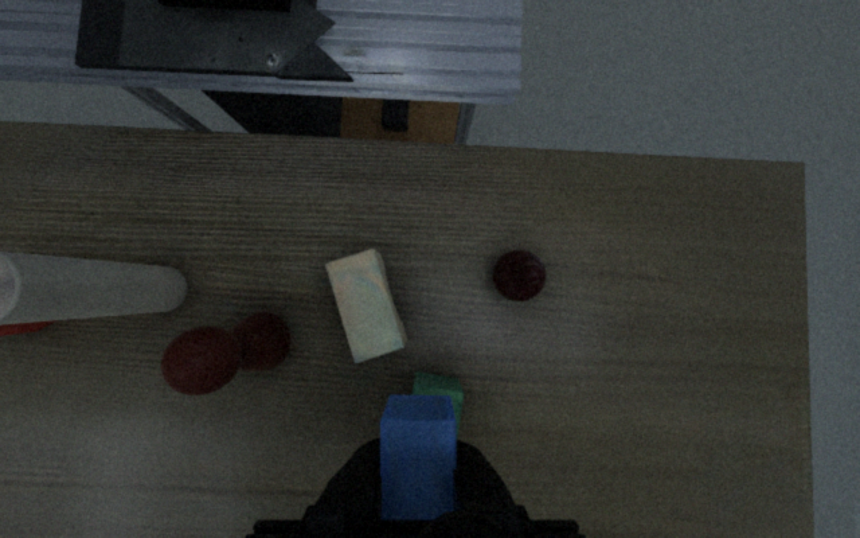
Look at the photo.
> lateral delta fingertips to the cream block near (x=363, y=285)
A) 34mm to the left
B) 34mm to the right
A
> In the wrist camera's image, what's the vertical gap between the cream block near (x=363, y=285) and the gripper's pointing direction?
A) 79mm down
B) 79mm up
B
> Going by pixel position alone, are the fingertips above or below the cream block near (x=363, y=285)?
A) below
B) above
A
